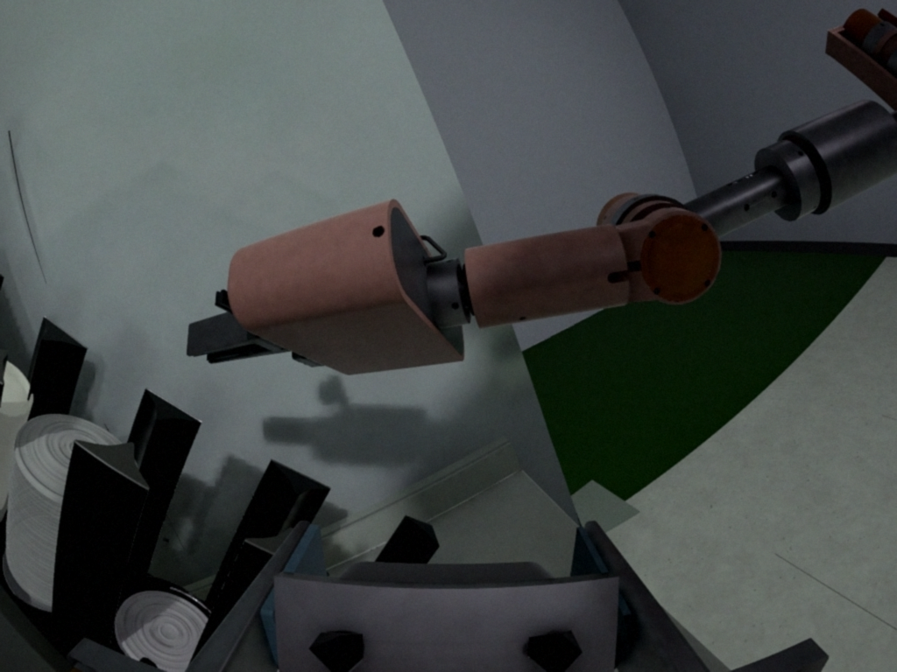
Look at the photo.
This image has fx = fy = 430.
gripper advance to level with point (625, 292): 89 millimeters
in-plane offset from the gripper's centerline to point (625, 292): 87 millimeters to the right; 81 millimeters up
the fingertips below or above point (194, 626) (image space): above
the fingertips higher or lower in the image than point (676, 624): higher
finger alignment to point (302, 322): 65 millimeters to the left; 67 millimeters up
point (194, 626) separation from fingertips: 307 millimeters
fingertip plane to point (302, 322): 73 millimeters
